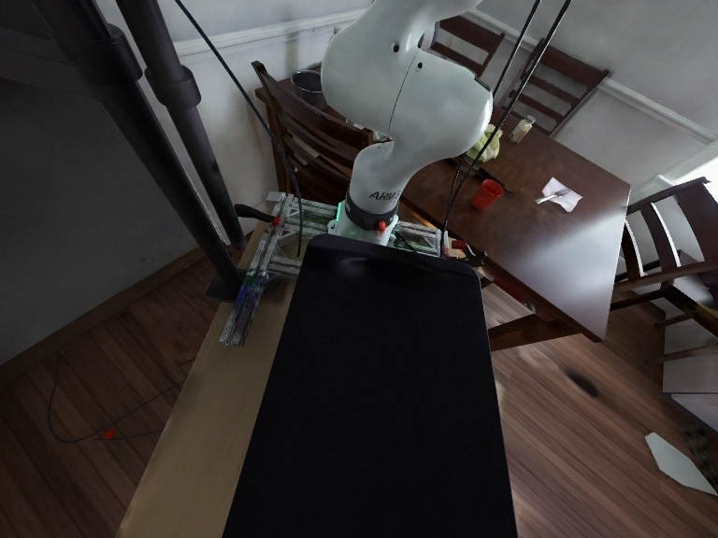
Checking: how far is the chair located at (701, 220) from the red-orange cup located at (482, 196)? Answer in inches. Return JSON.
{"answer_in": 33.0}
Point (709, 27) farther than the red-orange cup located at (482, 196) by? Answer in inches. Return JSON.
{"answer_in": 10.2}
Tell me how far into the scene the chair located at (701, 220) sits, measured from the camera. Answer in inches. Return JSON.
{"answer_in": 33.7}
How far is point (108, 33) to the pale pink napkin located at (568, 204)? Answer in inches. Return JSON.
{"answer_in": 52.6}
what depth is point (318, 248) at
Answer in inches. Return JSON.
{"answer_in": 14.0}
